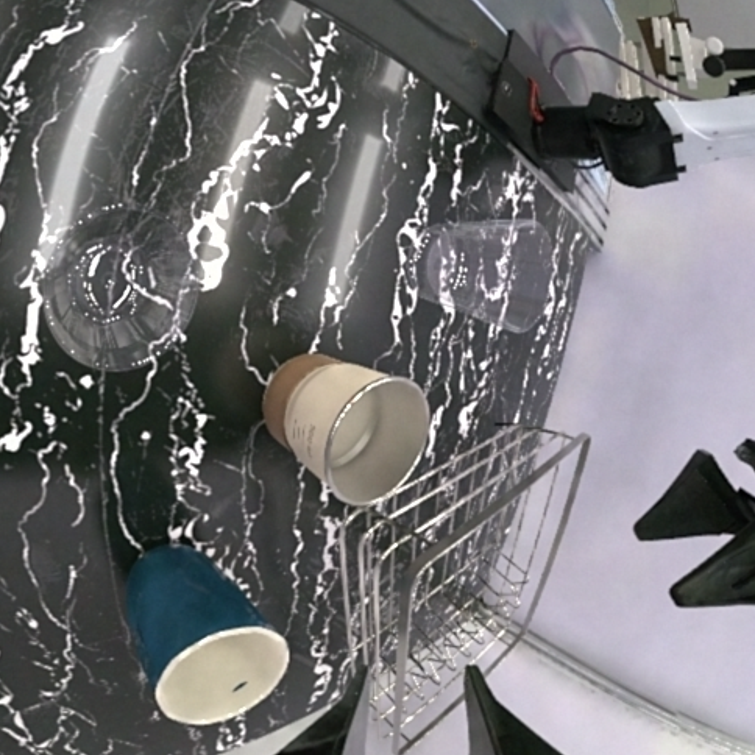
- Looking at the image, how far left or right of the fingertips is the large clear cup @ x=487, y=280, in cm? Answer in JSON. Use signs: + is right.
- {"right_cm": 4.6}
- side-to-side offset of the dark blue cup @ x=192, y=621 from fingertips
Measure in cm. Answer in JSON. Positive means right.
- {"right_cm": -11.1}
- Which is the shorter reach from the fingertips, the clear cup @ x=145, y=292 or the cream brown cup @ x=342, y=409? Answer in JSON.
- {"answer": "cream brown cup"}
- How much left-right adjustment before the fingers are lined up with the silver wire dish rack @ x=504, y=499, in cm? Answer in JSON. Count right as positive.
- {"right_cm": 7.2}
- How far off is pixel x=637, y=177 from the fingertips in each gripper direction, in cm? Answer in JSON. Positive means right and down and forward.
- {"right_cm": 21.2, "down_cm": -35.0, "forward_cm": 13.6}
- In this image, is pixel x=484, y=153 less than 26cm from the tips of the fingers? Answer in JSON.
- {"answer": false}
